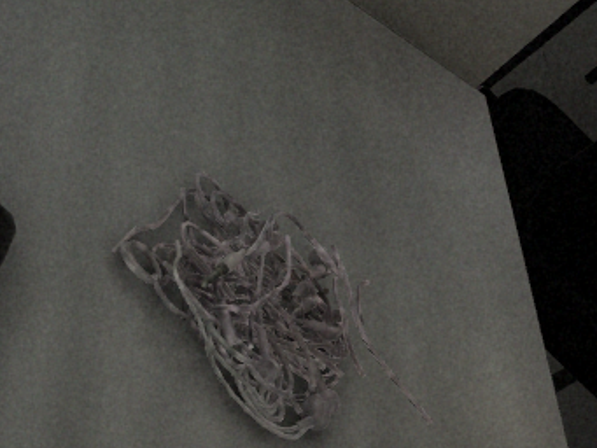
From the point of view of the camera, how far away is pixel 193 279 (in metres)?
0.501

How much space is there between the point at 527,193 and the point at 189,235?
3.071 feet

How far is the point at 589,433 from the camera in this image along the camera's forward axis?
231.1 cm

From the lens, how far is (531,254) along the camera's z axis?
1.339 m

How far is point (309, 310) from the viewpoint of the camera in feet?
1.797

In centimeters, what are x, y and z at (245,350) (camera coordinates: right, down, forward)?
(-2.2, 5.2, 50.3)

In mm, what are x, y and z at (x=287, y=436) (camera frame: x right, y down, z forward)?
(-4, 88, 506)

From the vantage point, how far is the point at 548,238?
1.229 m

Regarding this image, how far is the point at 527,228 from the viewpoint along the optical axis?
1.373 m

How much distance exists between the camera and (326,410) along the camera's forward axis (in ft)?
1.710

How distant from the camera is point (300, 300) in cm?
54.1

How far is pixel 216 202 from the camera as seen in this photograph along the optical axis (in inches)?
22.51

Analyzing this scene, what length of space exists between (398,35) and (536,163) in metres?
0.696

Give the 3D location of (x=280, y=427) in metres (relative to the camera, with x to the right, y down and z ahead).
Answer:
(-0.007, 0.084, 0.507)

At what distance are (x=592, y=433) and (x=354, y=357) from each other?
1.910 metres
